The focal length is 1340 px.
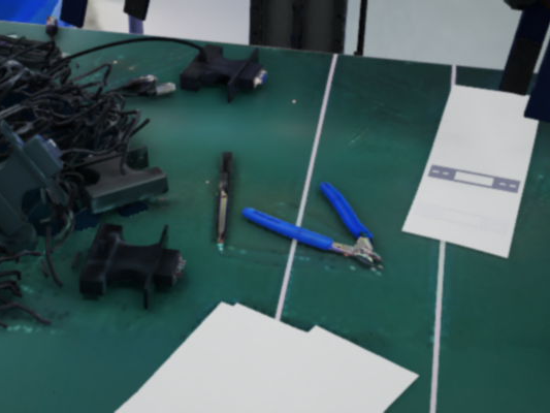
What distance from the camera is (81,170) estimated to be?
1208 millimetres

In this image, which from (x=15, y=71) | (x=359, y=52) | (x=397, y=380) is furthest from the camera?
(x=359, y=52)

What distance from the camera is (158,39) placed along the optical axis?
137.6 cm

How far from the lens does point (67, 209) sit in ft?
3.825

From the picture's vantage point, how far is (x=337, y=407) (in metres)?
0.994

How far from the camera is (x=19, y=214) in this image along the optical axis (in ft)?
3.647

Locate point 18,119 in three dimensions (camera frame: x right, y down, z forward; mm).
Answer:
(-231, -79, 1203)

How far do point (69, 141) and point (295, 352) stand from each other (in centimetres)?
31.0

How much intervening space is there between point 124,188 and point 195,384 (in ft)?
0.768

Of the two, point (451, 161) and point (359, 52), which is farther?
point (359, 52)

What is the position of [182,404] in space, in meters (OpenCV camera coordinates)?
(-0.069, 0.146, 0.990)

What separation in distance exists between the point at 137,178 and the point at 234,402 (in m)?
0.273

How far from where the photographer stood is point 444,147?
1.302m

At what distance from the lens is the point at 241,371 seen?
1023mm

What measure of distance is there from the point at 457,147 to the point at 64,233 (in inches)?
15.55

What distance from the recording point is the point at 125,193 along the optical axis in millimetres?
1176

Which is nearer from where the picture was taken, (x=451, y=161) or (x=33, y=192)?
(x=33, y=192)
